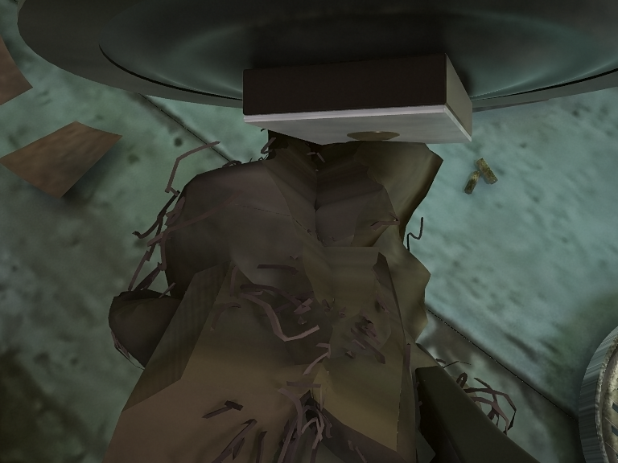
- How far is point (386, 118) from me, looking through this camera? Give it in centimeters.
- 8.4 cm.
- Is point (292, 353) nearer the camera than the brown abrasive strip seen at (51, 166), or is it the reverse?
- Point (292, 353).
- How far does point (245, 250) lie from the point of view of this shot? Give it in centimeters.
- 8.1 cm.
